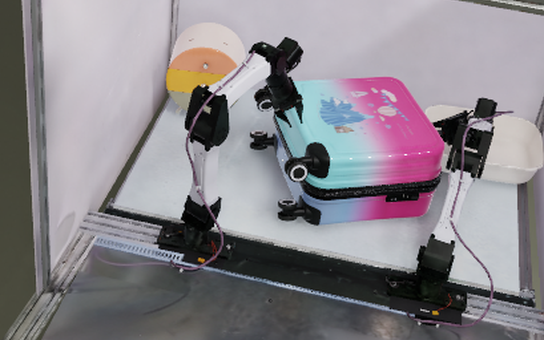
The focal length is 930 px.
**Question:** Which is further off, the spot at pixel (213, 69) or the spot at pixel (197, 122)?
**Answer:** the spot at pixel (213, 69)

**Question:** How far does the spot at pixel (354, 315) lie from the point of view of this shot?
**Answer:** approximately 2.35 meters

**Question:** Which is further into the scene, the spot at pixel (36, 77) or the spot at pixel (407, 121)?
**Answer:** the spot at pixel (407, 121)

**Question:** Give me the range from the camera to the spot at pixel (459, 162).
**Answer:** approximately 2.42 meters

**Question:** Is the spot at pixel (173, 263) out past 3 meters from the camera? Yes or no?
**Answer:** no

